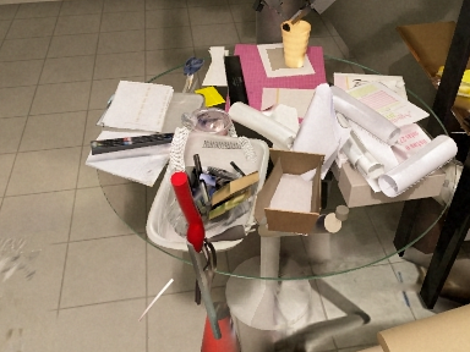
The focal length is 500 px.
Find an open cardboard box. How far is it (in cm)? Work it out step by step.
Pixel: (290, 196)
Opposite edges: (284, 232), (294, 151)
Size in the image = sqrt((294 - 284)^2 + (232 - 151)^2) = 82 px
Real size ≈ 17.8 cm
Distance from the camera = focal length * real size / size in the image = 500 * 17.8 / 82 = 108.5 cm
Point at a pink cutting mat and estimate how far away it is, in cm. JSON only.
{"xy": [255, 62], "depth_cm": 164.1}
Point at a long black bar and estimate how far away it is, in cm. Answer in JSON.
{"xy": [234, 91], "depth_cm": 150.8}
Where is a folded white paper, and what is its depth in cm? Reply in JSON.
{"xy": [318, 115], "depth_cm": 117.5}
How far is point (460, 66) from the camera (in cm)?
141.8
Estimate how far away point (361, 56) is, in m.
3.02
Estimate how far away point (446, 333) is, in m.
1.05
